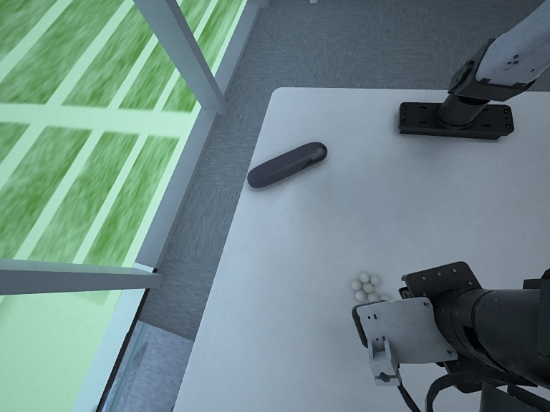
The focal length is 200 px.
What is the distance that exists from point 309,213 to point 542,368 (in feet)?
1.107

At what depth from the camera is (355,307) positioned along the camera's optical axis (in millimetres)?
230

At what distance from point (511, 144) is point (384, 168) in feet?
0.800

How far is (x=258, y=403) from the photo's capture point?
0.333m

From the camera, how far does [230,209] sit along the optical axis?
1.335 metres

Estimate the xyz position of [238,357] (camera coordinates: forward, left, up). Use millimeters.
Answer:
(361, 65, -272)

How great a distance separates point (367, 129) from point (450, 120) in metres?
0.150

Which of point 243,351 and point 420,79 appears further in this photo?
point 420,79

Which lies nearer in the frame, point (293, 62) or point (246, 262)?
point (246, 262)

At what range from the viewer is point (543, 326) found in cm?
9.4

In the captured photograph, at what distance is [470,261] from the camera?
34.8cm

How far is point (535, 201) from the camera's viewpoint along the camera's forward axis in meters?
0.362

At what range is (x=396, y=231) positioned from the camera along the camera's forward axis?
0.387m

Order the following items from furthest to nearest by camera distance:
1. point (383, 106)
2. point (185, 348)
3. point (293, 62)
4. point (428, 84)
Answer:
1. point (293, 62)
2. point (428, 84)
3. point (185, 348)
4. point (383, 106)

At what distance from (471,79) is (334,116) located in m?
0.253

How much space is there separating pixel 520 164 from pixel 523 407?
1.597 ft

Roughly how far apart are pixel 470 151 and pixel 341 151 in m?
0.254

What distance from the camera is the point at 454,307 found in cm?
17.0

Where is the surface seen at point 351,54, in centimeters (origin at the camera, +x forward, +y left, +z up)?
(162.4, -62.2, 123.0)

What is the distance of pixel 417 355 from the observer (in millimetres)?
183

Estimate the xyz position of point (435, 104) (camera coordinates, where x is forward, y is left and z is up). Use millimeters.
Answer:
(436, -349, 222)

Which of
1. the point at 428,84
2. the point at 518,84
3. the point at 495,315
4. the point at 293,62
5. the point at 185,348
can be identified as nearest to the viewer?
the point at 495,315

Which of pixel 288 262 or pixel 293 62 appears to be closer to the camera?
pixel 288 262
